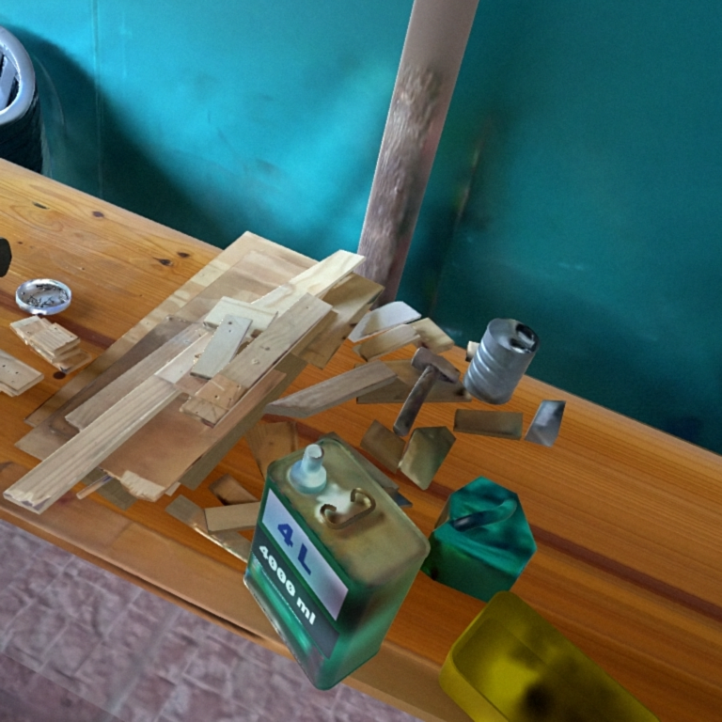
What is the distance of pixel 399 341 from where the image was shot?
1.296 metres

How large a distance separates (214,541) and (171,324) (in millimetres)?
449

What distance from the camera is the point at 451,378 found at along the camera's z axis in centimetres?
124.0

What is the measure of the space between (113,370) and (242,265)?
0.428 m

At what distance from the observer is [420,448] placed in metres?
1.076

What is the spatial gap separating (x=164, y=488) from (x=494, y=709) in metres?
0.482

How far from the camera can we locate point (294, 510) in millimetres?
676

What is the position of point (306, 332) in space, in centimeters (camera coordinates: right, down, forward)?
(-9.9, -5.2, 116.9)

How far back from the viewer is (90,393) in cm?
100.5

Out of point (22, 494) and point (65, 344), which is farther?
point (65, 344)

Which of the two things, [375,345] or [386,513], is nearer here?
[386,513]

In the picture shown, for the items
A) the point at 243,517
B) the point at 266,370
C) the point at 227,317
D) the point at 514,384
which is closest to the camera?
the point at 243,517

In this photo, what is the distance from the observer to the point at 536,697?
0.828 metres

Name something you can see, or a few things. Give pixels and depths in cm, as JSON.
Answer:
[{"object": "hammer", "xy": [431, 366], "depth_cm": 123.2}, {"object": "green tin", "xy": [327, 512], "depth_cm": 68.9}]

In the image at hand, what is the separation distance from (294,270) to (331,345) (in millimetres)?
310

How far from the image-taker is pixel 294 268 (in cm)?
143.1

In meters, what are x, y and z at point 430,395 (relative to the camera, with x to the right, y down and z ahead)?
(0.129, 0.064, 1.216)

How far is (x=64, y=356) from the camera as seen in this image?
1052 millimetres
